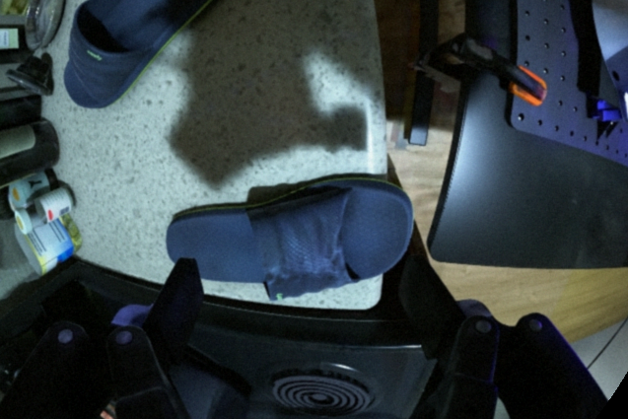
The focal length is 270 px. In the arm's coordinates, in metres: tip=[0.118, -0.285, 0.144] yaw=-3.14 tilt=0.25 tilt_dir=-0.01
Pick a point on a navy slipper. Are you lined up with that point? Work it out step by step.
Navy slipper: at (357, 223)
Going straight down, the gripper lands at: (334, 166)
Error right in the picture ≈ 0.025 m
Error up in the picture ≈ -0.046 m
Picture right, in the arm's axes = (cos(yaw), sin(yaw)) = (cos(-3.14), sin(-3.14)) = (-1.000, -0.002)
Picture up, in the arm's axes = (-sin(yaw), cos(yaw)) = (0.002, -1.000)
Move = error right × picture right + error up × picture up = 0.025 × (-1.000, -0.002) + (-0.046) × (0.002, -1.000) = (-0.025, 0.046) m
New position = tip + move = (0.118, -0.285) + (-0.025, 0.046) = (0.093, -0.239) m
Distance to move = √((-0.025)² + 0.046²) = 0.052 m
Lined up (within 0.02 m)? 0.052 ≥ 0.02, so no
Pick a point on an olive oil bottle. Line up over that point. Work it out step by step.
Olive oil bottle: at (17, 155)
Going straight down, the gripper lands at: (334, 166)
Error right in the picture ≈ -0.442 m
Error up in the picture ≈ 0.013 m
Picture right, in the arm's axes = (cos(yaw), sin(yaw)) = (cos(-3.14), sin(-3.14)) = (-1.000, -0.002)
Picture up, in the arm's axes = (-sin(yaw), cos(yaw)) = (0.002, -1.000)
Move = error right × picture right + error up × picture up = -0.442 × (-1.000, -0.002) + 0.013 × (0.002, -1.000) = (0.442, -0.012) m
New position = tip + move = (0.118, -0.285) + (0.442, -0.012) = (0.560, -0.297) m
Distance to move = √(0.442² + (-0.012)²) = 0.442 m
Lined up to begin with (within 0.02 m)? 0.442 ≥ 0.02, so no
